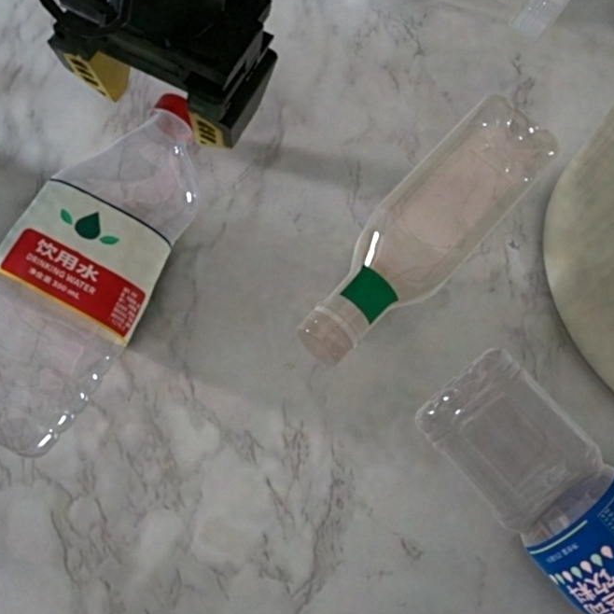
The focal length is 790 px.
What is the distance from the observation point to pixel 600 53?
559mm

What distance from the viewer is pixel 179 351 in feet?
1.484

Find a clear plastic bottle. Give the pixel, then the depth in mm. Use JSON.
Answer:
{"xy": [397, 239], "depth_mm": 433}

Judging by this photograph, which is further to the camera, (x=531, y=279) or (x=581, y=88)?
(x=581, y=88)

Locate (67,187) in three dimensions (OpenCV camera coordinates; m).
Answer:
(-0.133, -0.067, 0.427)

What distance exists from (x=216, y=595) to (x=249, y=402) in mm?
101

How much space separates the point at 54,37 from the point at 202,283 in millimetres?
161

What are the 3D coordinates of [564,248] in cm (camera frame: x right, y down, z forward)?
(14.7, -3.4, 46.8)

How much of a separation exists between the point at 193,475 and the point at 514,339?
20.4 centimetres

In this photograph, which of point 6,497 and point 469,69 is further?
point 469,69

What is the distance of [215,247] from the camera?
475 millimetres

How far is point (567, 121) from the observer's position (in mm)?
537

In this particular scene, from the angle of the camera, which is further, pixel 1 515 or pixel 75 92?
pixel 75 92

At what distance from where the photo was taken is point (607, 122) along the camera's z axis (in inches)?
17.12

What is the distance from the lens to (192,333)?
457mm

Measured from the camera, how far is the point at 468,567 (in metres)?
0.440

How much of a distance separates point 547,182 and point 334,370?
7.54 inches

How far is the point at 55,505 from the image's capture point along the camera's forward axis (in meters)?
0.418
